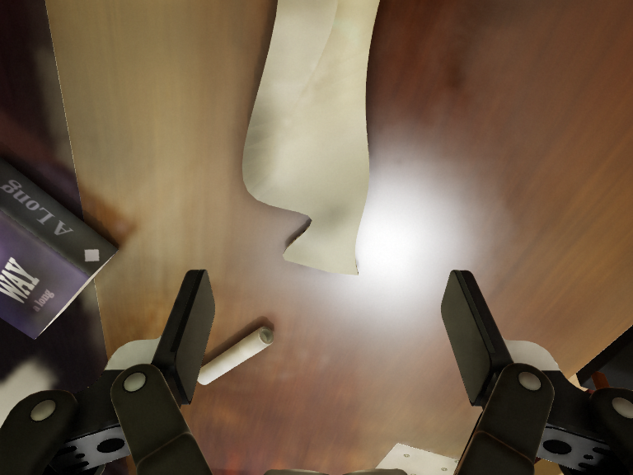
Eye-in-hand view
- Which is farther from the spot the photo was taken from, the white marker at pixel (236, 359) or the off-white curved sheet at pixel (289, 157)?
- The white marker
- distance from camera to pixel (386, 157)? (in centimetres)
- Roughly 19cm
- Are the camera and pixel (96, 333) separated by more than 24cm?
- Yes
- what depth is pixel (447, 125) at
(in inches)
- Roughly 7in
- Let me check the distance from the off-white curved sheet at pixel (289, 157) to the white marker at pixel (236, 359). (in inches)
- Roughly 7in
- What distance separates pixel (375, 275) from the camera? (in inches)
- Roughly 9in
